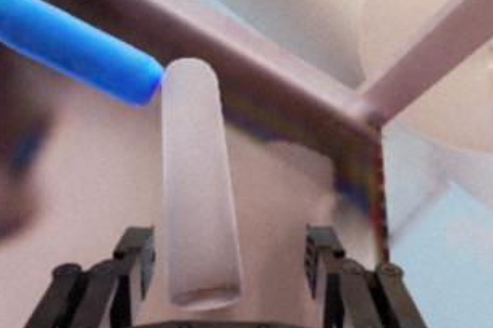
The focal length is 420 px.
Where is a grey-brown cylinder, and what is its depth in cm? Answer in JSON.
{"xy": [193, 191], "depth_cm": 19.3}
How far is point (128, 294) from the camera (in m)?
0.12
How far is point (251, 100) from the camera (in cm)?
30.0
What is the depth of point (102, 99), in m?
0.24
